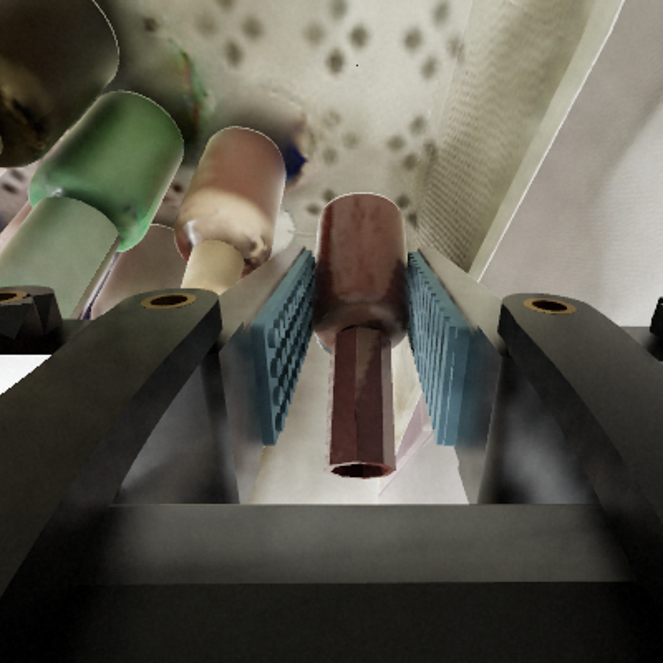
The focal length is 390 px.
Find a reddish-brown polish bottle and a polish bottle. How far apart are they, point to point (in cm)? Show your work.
Reddish-brown polish bottle: at (358, 307), depth ≈ 9.8 cm
Polish bottle: at (234, 209), depth ≈ 10.3 cm
Difference in the image plane ≈ 4.2 cm
Depth difference = 10.3 − 9.8 = 0.5 cm
Straight-line distance = √(difference in the image plane² + depth difference²) = √(4.2² + 0.5²) = 4.2 cm
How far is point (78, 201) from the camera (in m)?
0.09
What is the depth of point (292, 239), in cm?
16.7
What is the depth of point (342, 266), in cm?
10.3
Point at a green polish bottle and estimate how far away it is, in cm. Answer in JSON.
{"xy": [130, 174], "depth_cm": 10.2}
